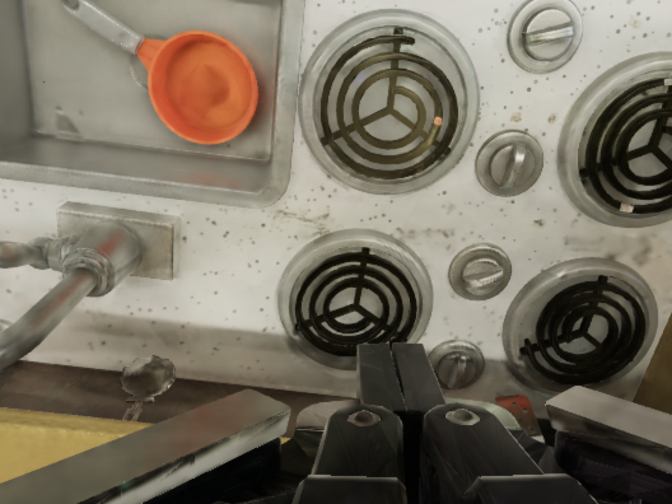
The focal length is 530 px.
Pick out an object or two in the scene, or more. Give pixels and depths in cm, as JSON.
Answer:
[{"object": "tap lever", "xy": [32, 256], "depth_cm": 37.5}, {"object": "hob knob", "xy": [537, 36], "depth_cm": 36.0}, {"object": "hanging utensil", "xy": [153, 374], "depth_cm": 40.8}, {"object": "orange pot", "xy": [220, 80], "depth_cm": 45.4}, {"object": "tap spout", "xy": [42, 325], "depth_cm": 30.7}]

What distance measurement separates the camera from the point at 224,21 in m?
0.437

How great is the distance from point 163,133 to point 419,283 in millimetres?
262

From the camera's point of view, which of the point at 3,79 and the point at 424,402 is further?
the point at 3,79

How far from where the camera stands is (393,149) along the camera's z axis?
403mm

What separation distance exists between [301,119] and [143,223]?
149mm

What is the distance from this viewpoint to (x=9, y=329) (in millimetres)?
294

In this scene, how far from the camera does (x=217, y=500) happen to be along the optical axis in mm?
67

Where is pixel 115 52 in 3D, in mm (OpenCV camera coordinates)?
(-186, -168, 449)

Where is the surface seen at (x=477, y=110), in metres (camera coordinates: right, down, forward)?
(0.105, -0.105, 0.388)

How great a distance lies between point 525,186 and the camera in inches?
16.33

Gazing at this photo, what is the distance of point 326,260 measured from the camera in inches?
17.08

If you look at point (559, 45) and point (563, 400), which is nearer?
point (563, 400)

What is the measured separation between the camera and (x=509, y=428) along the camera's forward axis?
0.287ft

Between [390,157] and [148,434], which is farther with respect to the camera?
[390,157]

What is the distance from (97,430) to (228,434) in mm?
169

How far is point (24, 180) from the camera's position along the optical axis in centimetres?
42.0

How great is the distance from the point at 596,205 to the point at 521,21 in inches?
6.05
